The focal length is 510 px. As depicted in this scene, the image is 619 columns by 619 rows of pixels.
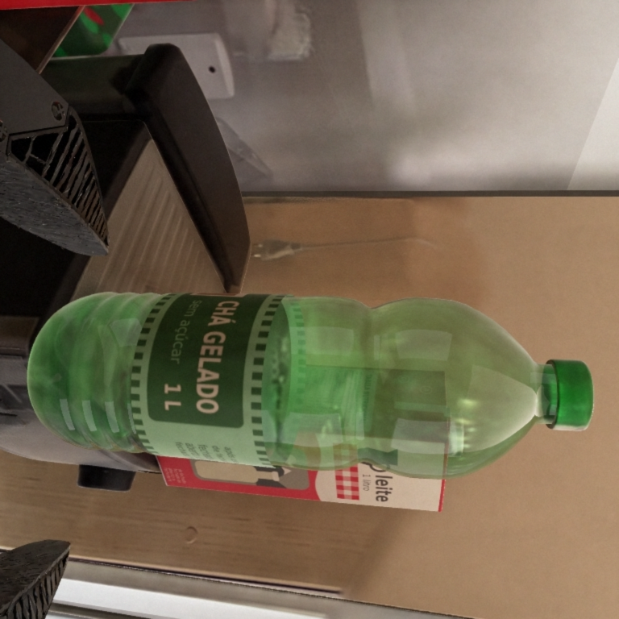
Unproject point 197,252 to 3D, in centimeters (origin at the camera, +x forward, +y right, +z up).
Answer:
(42.0, -9.3, 4.7)

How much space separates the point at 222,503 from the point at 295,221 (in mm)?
326

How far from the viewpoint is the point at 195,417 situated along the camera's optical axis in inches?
8.30

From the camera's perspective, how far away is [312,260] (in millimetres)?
578

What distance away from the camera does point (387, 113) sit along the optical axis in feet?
1.912

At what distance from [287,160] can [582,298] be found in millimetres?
385

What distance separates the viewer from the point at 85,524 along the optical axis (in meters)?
0.460

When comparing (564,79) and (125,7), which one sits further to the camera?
(564,79)

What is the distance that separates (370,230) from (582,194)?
0.287 metres

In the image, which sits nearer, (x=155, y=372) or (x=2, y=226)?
(x=155, y=372)

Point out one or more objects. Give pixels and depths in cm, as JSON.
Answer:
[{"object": "green plastic bottle", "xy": [147, 384], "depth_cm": 21.3}]

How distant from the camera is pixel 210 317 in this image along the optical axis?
220 millimetres

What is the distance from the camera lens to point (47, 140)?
0.429ft

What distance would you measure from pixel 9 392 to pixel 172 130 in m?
0.199

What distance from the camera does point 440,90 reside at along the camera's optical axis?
0.550m

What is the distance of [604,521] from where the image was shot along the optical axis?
1.324ft

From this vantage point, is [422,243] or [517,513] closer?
[517,513]

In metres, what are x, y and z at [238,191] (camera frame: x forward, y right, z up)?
(0.491, -0.068, 0.114)
